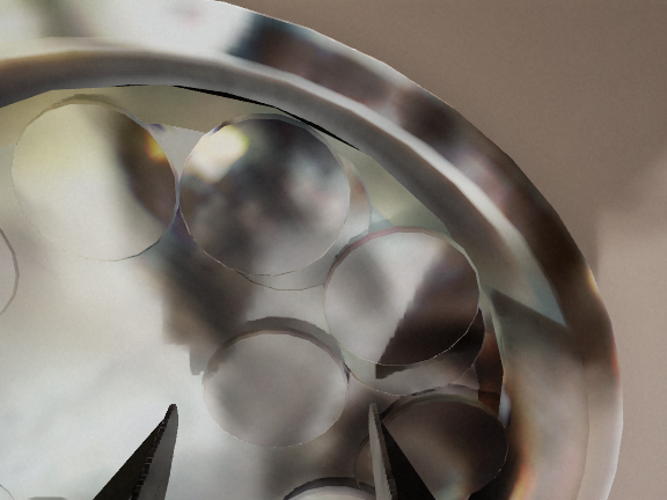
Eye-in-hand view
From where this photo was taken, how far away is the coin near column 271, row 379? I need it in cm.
10.0
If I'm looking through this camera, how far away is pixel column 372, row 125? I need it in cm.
7.9
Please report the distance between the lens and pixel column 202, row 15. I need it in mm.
65
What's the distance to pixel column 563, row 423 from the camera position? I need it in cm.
10.0
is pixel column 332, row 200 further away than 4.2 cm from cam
Yep.
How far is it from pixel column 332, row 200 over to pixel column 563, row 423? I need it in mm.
53
